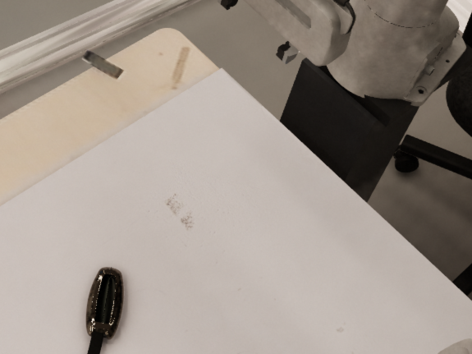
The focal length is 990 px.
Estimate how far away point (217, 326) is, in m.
1.173
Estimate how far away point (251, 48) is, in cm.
230.7
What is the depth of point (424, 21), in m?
1.296
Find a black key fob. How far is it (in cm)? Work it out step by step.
Location: (98, 314)
Endpoints: (100, 351), (108, 267)
Span in pixels = sqrt((108 - 100)^2 + (351 - 267)^2) = 84 px
Physical span ≈ 10.2 cm
Distance from the camera = focal length * physical span / span in pixels = 990 * 10.2 / 84 = 120.2 cm
